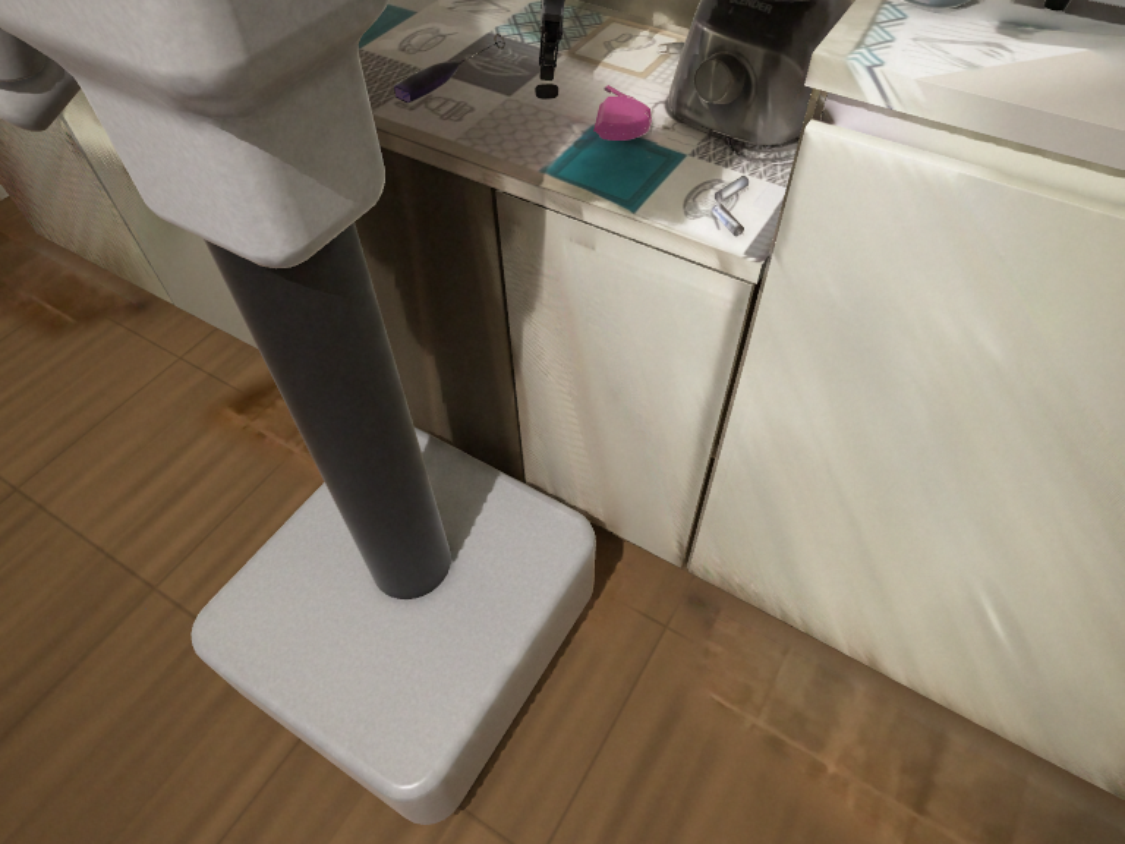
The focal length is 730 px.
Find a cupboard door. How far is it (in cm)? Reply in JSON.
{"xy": [44, 191], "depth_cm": 173.2}
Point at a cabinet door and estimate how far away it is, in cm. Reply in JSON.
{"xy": [630, 362], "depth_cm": 101.0}
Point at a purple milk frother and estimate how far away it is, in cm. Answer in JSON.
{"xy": [446, 71], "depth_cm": 99.6}
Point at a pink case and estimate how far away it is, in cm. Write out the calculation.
Position in the image: (614, 117)
Edge pixels: (597, 109), (650, 124)
Apparent size = √((650 - 597)² + (124 - 109)²) = 55 px
Actual size ≈ 7.4 cm
Distance = focal length × actual size / apparent size = 730 × 7.4 / 55 = 98.2 cm
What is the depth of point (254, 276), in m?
0.63
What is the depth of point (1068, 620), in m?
0.90
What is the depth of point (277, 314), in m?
0.67
